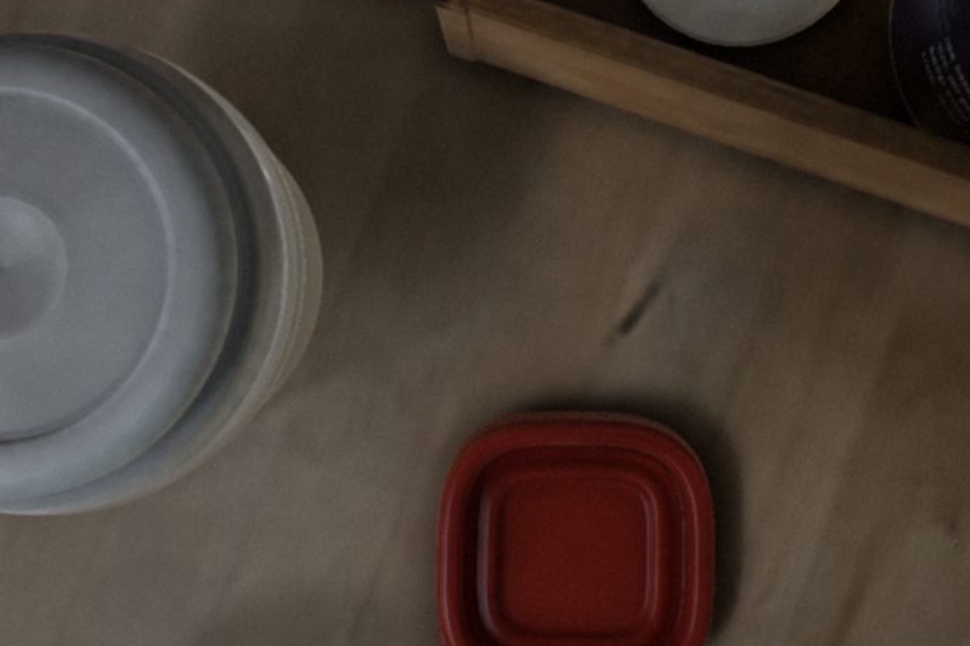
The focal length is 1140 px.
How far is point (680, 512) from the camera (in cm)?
27.6
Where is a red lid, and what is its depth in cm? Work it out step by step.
Pixel: (599, 564)
Edge pixels: (435, 556), (714, 556)
Apparent span = 714 - 435 = 279 px
Actual span: about 6.6 cm
Depth = focal length * actual span / apparent span = 1140 * 6.6 / 279 = 27.0 cm
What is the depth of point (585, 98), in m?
0.29
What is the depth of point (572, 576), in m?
0.28
